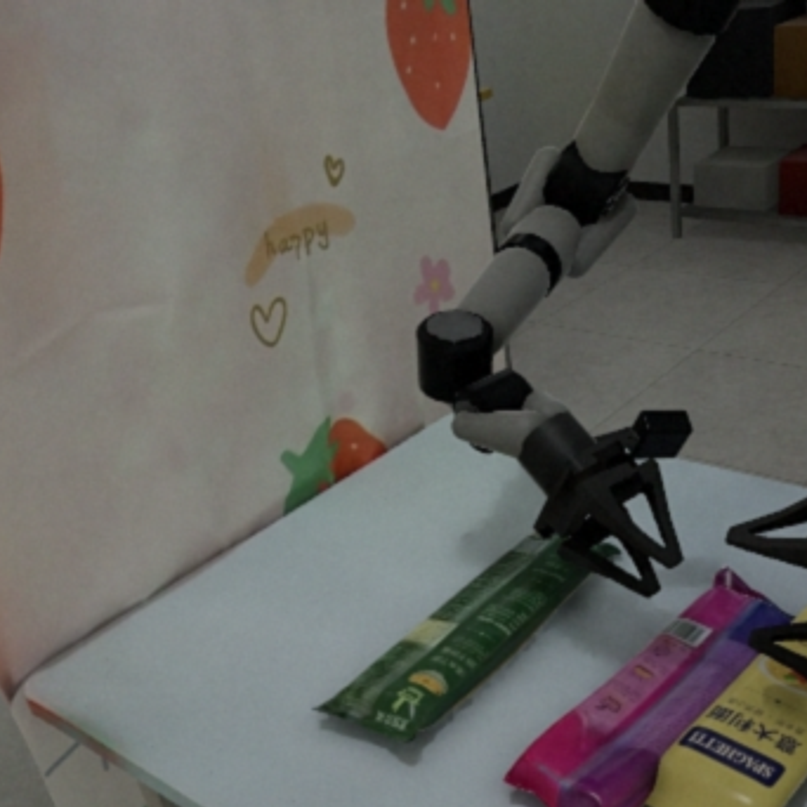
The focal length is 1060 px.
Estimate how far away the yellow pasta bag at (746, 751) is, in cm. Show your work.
Actual size ~ 8.2 cm
Edge pixels: (700, 716), (797, 789)
Size in pixels = sqrt((797 - 700)**2 + (789 - 716)**2) = 121 px
Distance from the camera = focal length * actual size / size in pixels = 1060 * 8.2 / 121 = 71.8 cm
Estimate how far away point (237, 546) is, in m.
1.085
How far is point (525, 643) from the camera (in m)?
0.883
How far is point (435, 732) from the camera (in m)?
0.808
